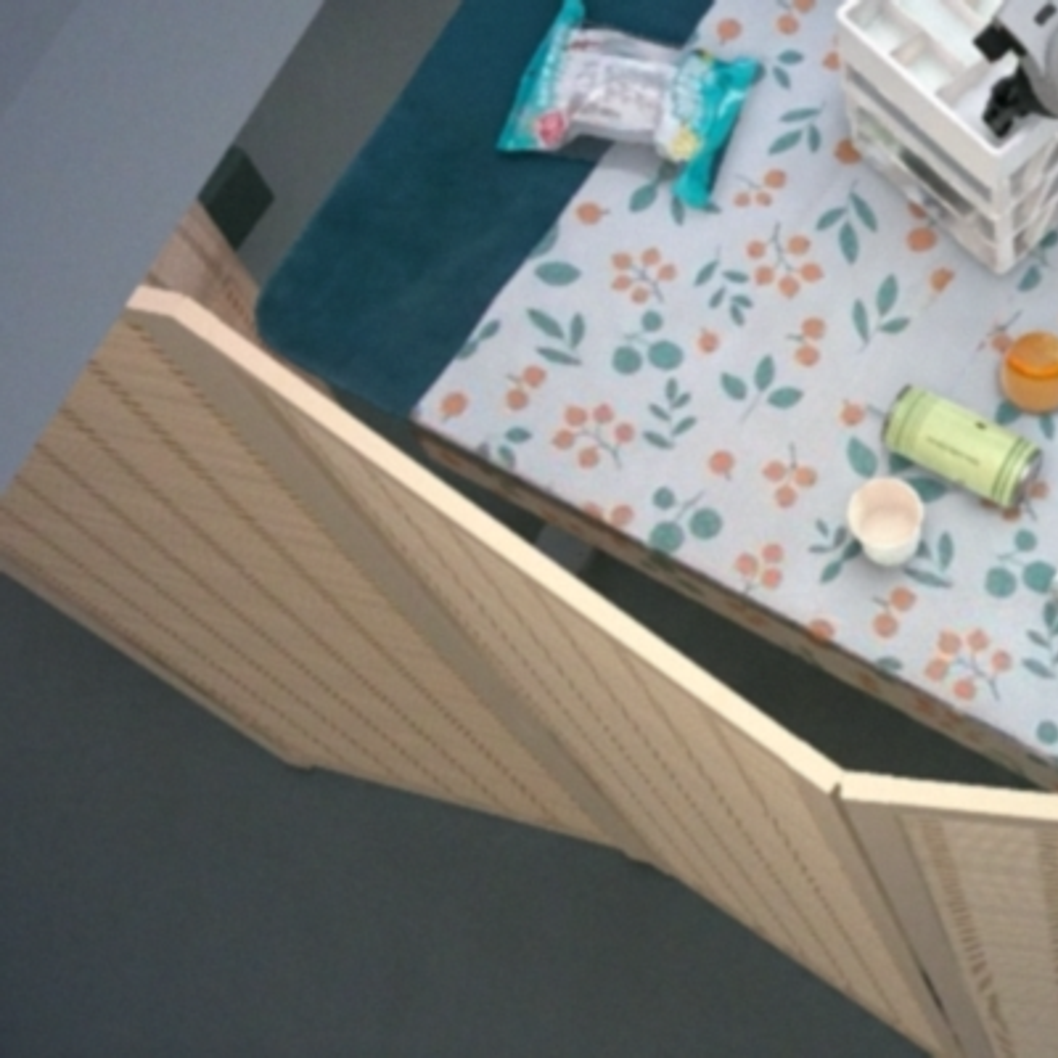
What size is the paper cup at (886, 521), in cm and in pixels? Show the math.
Actual size ≈ 8.2 cm
Edge pixels: (886, 479), (886, 565)
Apparent size = 565 - 479 = 86 px
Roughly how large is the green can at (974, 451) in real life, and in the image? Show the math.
Actual size ≈ 15.5 cm
Edge pixels: (888, 409), (1033, 481)
Apparent size = √((1033 - 888)² + (481 - 409)²) = 162 px
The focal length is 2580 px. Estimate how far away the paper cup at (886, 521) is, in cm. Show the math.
Distance = focal length × actual size / apparent size = 2580 × 8.2 / 86 = 246.0 cm
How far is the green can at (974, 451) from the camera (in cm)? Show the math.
Distance = focal length × actual size / apparent size = 2580 × 15.5 / 162 = 246.9 cm
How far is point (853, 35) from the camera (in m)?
2.368
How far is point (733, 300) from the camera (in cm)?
255.7
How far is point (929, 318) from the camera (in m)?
2.533
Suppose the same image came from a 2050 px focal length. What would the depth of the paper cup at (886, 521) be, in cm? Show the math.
Distance = focal length × actual size / apparent size = 2050 × 8.2 / 86 = 195.5 cm
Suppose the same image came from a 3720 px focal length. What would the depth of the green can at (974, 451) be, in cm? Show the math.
Distance = focal length × actual size / apparent size = 3720 × 15.5 / 162 = 355.9 cm
